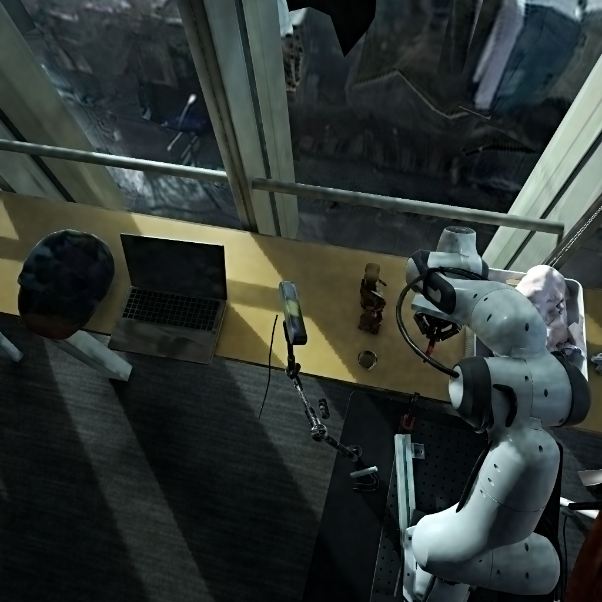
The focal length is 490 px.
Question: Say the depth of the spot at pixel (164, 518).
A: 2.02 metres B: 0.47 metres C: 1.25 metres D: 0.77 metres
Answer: A: 2.02 metres

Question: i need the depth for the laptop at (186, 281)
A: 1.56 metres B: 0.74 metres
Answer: A: 1.56 metres

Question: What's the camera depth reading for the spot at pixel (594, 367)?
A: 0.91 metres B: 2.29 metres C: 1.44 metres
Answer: C: 1.44 metres

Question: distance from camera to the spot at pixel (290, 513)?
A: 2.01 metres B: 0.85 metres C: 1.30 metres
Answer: A: 2.01 metres

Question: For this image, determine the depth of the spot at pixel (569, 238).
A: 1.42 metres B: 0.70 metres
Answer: A: 1.42 metres

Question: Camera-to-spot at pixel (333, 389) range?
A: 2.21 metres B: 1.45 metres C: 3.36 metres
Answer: A: 2.21 metres

